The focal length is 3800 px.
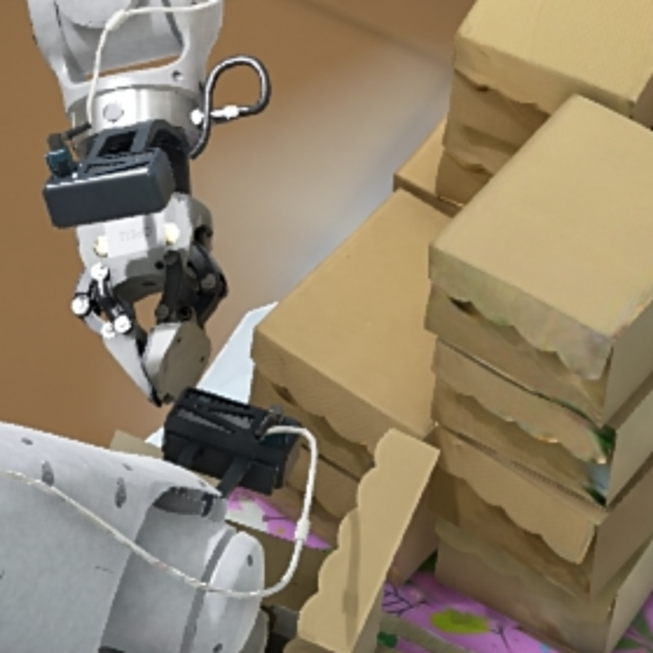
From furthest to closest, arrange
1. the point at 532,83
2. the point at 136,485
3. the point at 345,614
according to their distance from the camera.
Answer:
the point at 532,83, the point at 345,614, the point at 136,485

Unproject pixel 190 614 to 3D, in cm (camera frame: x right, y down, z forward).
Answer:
(-6.4, 13.5, 178.2)

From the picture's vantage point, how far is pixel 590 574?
2.07 m

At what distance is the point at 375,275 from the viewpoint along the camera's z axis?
214.4 centimetres

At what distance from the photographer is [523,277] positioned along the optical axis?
196.0cm

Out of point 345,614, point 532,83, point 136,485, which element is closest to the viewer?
point 136,485

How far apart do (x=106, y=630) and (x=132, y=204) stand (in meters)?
0.35

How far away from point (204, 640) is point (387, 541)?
182 millimetres

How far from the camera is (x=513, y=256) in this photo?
197.0cm

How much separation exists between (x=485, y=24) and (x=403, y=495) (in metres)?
0.28

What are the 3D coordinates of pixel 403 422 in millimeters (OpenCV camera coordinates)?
(42, 53, 2078)

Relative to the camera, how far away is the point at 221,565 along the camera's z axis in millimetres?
1782

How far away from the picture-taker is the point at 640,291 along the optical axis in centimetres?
195.9

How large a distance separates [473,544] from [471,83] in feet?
0.86

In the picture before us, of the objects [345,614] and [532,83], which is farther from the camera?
[532,83]

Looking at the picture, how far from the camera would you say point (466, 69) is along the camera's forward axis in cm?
208.6

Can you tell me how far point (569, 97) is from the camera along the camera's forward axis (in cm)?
206.5

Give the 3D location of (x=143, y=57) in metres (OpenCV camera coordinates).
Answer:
(-0.107, -0.158, 2.223)

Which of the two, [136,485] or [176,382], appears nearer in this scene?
[136,485]

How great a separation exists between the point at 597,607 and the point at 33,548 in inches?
20.10

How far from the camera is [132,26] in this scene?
2.20 m

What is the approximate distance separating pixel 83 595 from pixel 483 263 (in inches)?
13.58

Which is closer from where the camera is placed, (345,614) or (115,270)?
(345,614)
